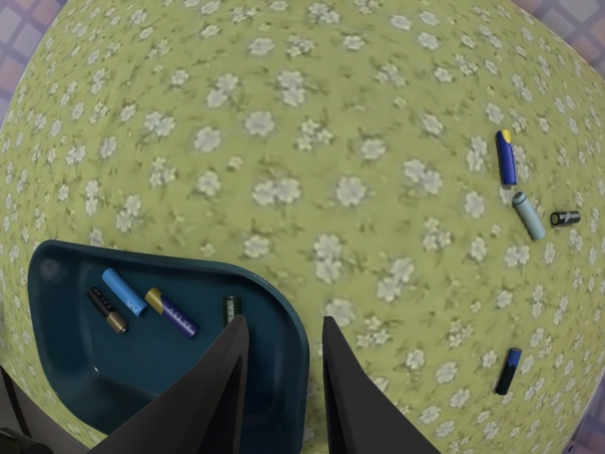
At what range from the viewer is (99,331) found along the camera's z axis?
0.616 feet

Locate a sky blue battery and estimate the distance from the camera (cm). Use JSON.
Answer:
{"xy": [115, 280], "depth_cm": 17.7}

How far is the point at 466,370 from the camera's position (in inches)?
7.17

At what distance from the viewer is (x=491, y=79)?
18.5cm

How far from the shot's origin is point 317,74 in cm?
19.0

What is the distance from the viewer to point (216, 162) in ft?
0.624

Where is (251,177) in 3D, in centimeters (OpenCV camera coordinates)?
(-3.8, -3.6, 18.9)

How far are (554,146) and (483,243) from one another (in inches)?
6.31

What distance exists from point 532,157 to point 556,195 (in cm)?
5.3

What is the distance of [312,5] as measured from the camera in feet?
0.628

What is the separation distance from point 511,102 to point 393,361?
0.272 m

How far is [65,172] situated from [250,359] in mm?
268

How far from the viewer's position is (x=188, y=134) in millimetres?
192

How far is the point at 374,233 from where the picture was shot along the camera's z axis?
0.186m

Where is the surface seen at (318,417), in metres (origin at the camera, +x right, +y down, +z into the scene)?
(0.014, 0.164, 0.184)

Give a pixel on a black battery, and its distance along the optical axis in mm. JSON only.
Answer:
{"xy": [506, 378], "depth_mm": 168}
